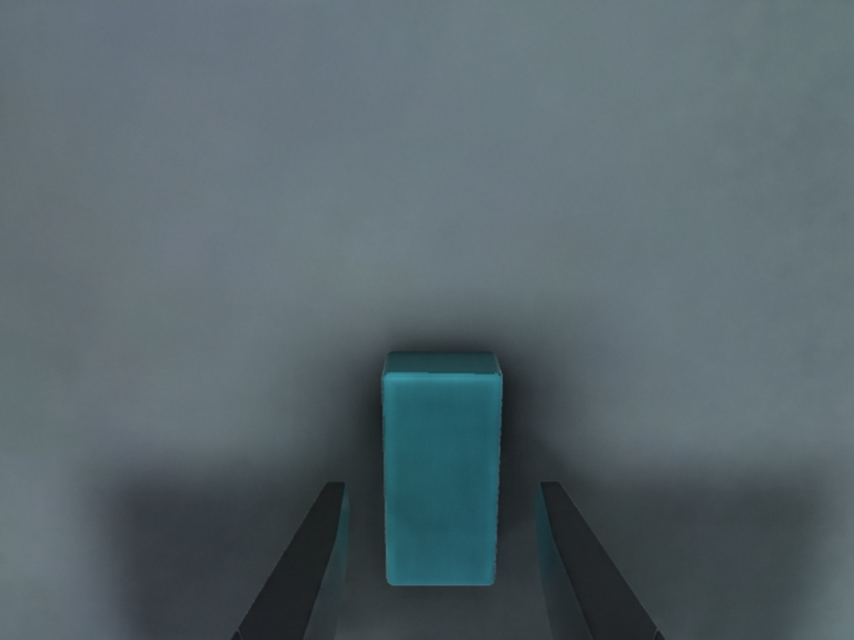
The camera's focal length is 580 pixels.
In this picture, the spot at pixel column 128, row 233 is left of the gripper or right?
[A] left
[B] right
[A]
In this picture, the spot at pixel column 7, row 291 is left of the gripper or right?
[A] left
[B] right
[A]
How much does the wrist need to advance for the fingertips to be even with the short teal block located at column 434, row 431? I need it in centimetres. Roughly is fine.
1 centimetre.
